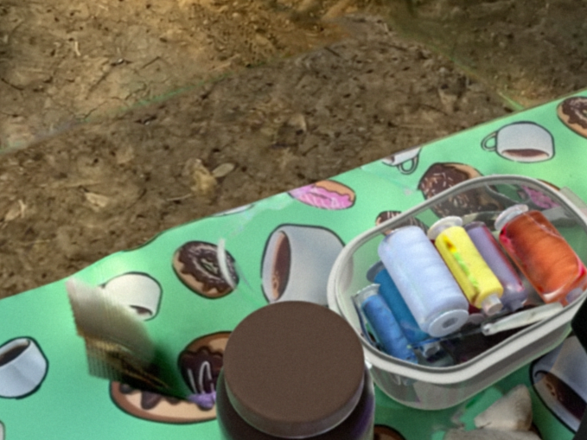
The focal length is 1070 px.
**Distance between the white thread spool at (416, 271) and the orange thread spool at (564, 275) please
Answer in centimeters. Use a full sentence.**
The white thread spool at (416, 271) and the orange thread spool at (564, 275) are 8.4 cm apart.

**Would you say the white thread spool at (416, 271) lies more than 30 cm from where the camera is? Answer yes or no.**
Yes.

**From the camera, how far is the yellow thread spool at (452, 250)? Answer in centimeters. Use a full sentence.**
The depth of the yellow thread spool at (452, 250) is 63.0 cm.

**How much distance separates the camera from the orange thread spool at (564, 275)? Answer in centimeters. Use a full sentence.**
Looking through the camera, the orange thread spool at (564, 275) is about 61.2 cm away.

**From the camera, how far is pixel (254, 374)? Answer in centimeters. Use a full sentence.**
Relative to the camera, pixel (254, 374) sits at a depth of 48.4 cm.

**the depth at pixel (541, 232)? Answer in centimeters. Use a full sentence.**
The camera depth at pixel (541, 232) is 62.9 cm.

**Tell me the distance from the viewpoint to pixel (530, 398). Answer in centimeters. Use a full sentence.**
Pixel (530, 398) lies at roughly 62.5 cm from the camera.

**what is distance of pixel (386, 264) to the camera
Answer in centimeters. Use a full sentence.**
The estimated depth of pixel (386, 264) from the camera is 62.7 cm.

